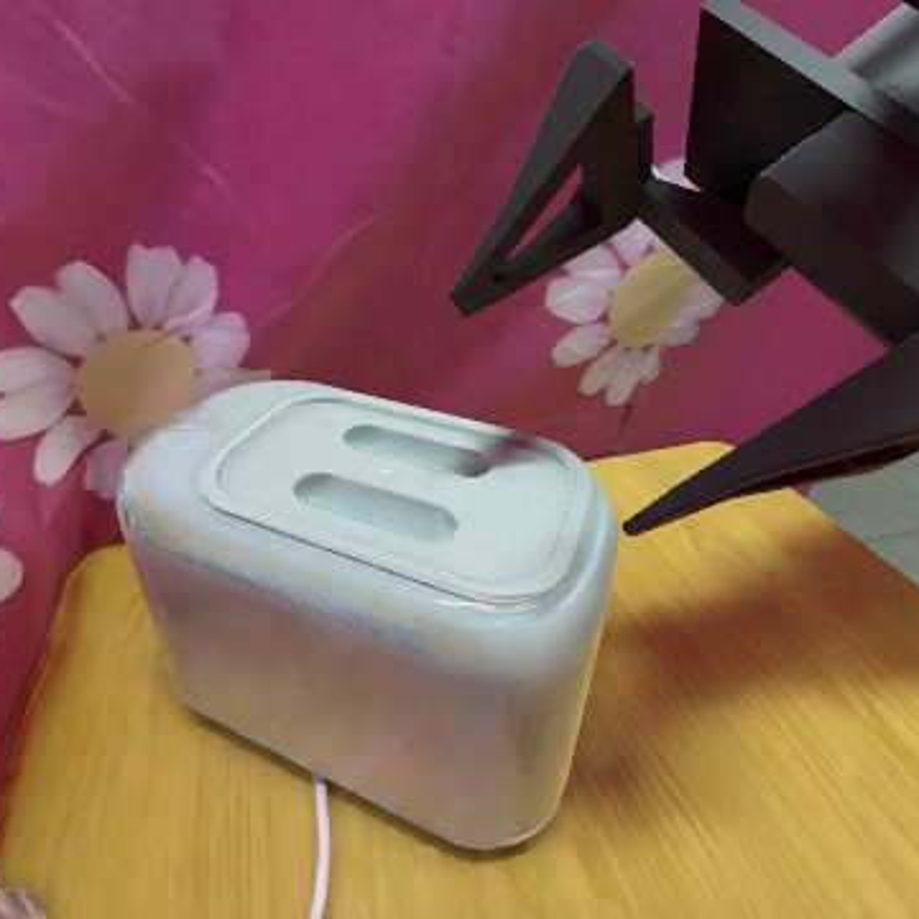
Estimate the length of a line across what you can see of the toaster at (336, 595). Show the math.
Real size ≈ 19.3 cm
Endpoints: (120, 522), (589, 680)
Size in the image = sqrt((589 - 120)^2 + (680 - 522)^2) = 495 px
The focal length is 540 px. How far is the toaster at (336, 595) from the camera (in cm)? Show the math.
Distance = focal length * real size / size in the image = 540 * 19.3 / 495 = 21.1 cm
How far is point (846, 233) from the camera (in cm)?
11.7
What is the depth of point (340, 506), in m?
0.225
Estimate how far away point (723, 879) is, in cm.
25.1
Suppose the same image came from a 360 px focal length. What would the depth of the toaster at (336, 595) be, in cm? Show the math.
Distance = focal length * real size / size in the image = 360 * 19.3 / 495 = 14.0 cm
